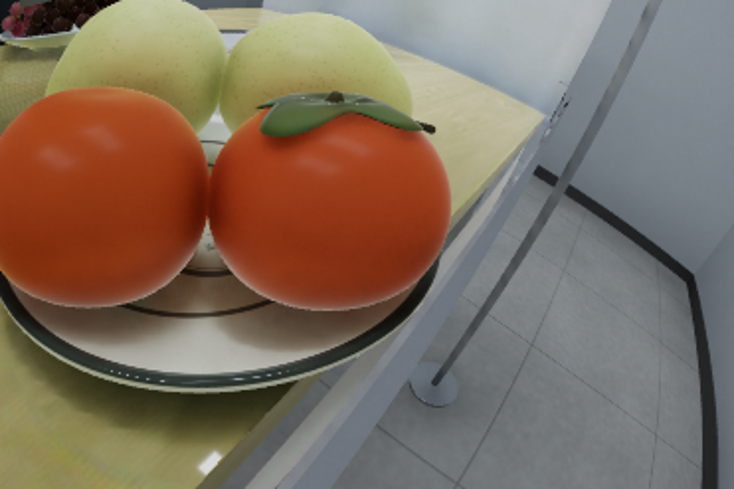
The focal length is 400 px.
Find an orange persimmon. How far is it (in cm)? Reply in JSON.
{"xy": [331, 218], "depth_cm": 8.5}
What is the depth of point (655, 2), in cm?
38.2
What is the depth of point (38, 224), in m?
0.06
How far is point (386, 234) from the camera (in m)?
0.09
